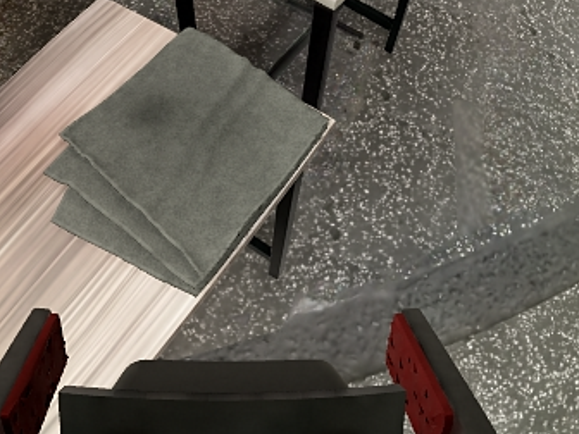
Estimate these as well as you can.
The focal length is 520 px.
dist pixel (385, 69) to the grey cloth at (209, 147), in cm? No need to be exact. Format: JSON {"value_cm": 71}
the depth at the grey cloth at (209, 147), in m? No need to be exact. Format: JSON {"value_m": 0.44}
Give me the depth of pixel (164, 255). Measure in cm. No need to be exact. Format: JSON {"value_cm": 41}
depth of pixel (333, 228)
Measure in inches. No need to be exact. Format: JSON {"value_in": 36}
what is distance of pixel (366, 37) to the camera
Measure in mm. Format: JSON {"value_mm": 1085}
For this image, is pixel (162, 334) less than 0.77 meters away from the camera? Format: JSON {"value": true}
